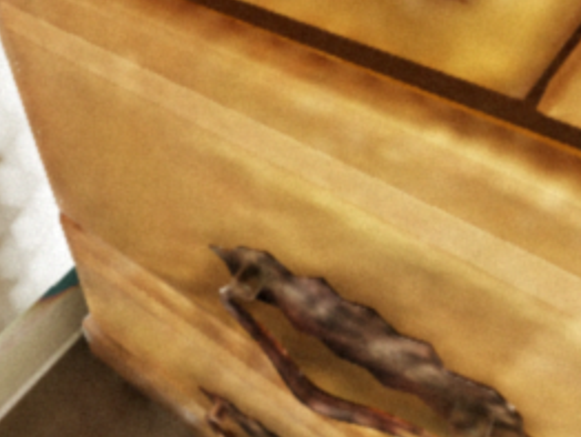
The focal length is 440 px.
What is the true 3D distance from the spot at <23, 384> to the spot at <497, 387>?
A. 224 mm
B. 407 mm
B
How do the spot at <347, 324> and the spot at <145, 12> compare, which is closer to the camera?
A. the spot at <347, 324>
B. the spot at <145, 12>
B
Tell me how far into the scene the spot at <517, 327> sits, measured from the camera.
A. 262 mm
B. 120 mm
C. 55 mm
B
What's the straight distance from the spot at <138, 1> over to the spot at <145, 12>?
6 mm
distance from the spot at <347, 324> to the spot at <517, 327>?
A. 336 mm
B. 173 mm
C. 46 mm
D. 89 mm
C
